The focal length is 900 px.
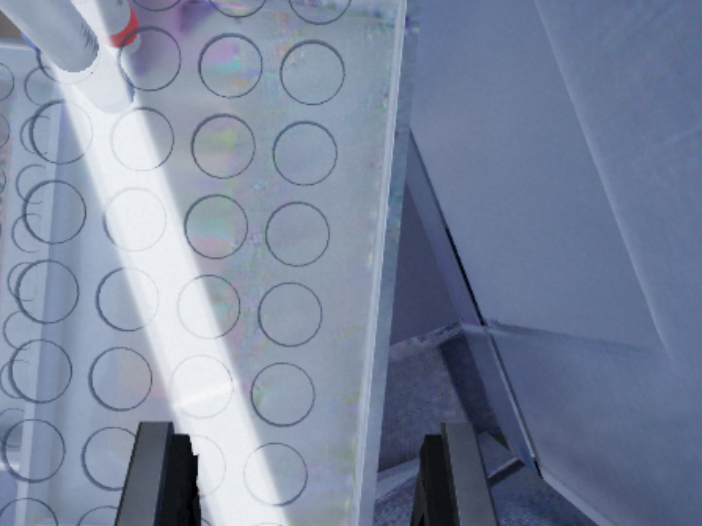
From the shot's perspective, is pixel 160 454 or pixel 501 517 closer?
pixel 160 454

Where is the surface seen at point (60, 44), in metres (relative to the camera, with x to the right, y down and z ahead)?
(-0.055, -0.042, 0.171)

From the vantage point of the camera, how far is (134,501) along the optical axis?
0.317 ft

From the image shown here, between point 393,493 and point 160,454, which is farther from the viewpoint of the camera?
point 393,493

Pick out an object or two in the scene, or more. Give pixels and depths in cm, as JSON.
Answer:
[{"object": "white marker", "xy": [68, 49], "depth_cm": 17.4}]

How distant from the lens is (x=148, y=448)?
0.103 metres

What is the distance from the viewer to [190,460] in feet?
0.340

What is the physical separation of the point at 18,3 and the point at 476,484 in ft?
0.355

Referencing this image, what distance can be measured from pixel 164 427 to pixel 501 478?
298mm

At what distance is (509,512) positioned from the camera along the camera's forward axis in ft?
1.087

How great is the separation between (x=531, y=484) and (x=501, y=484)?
0.018 meters

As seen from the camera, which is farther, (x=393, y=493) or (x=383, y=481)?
(x=383, y=481)

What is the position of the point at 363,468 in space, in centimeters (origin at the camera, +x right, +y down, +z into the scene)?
(0.3, 4.3, 18.5)

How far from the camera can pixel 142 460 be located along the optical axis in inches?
3.98

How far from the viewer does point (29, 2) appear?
15.0cm

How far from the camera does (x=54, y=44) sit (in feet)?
0.557

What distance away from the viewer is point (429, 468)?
10.3cm

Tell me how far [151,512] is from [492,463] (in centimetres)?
33.3
